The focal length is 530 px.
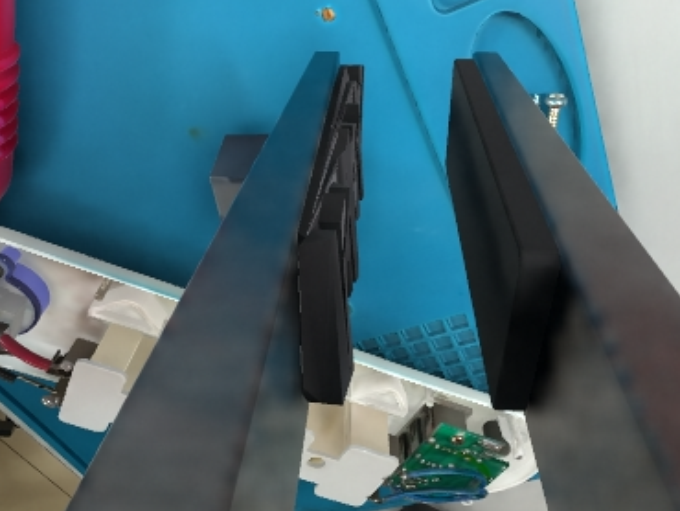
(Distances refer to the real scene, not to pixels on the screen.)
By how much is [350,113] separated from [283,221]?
2.4 centimetres

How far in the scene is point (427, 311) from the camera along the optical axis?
0.18 m

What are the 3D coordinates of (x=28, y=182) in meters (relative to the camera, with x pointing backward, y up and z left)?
(-0.154, 0.022, 0.088)

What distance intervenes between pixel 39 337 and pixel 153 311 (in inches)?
1.81

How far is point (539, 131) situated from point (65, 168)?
0.14 meters

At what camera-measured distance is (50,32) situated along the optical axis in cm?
12.5

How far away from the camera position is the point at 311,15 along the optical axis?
0.386 ft

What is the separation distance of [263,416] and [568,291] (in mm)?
23

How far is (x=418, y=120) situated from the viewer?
0.13 meters

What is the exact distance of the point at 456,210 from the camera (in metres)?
0.07

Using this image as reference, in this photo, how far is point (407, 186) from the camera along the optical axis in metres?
0.15

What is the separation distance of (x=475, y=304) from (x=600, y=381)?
0.089ft

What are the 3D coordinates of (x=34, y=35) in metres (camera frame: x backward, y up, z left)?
(-0.126, 0.054, 0.074)

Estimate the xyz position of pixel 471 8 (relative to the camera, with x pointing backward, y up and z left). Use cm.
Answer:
(-11.2, 5.7, -3.0)

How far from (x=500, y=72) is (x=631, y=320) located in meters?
0.05

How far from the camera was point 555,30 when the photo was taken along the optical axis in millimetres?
113

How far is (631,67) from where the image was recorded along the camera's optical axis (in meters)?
0.12

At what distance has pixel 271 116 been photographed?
135mm
